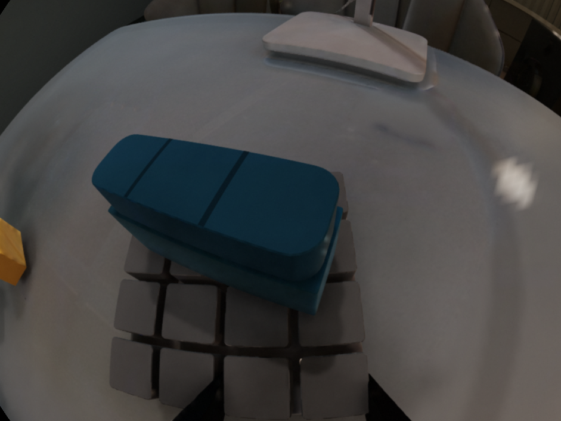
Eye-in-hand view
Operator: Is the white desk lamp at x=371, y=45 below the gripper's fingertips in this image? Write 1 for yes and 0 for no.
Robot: 0.
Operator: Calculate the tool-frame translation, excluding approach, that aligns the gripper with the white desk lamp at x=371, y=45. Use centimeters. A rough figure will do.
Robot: Right: 9 cm, up: 22 cm.
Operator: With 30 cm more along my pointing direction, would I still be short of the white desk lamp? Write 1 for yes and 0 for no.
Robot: 0
